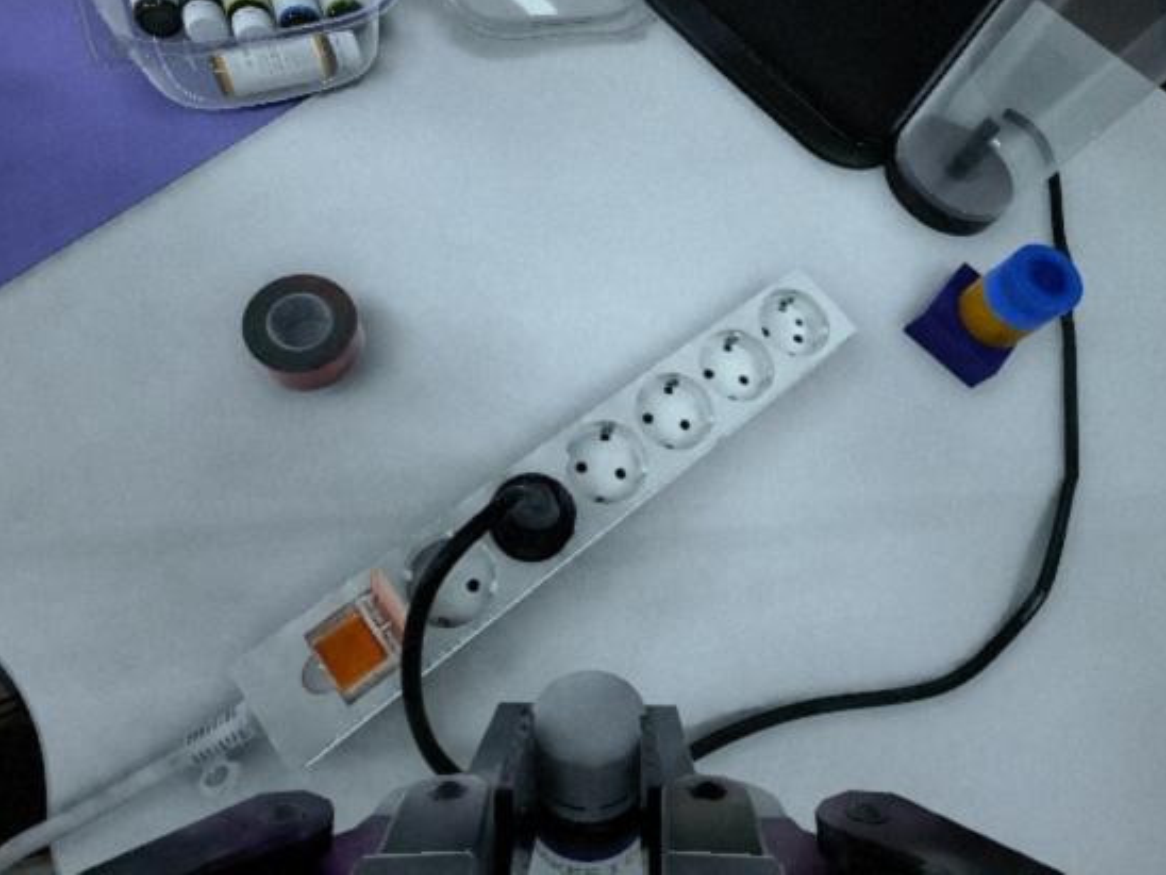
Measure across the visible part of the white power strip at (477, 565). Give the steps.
Actual size ≈ 35.3 cm
Opposite edges: (197, 766), (838, 308)
Apparent size = √((838 - 197)² + (766 - 308)²) = 788 px
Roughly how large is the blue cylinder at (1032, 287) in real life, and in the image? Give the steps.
Actual size ≈ 4.6 cm
Opposite edges: (997, 315), (1069, 260)
Apparent size = √((1069 - 997)² + (315 - 260)²) = 91 px
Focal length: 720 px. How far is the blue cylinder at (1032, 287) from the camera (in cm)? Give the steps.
Depth = focal length · actual size / apparent size = 720 · 4.6 / 91 = 36.4 cm
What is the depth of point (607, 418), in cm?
33.3
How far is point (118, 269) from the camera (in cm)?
36.2
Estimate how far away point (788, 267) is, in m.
0.43
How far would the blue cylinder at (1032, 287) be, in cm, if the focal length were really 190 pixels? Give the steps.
Depth = focal length · actual size / apparent size = 190 · 4.6 / 91 = 9.6 cm
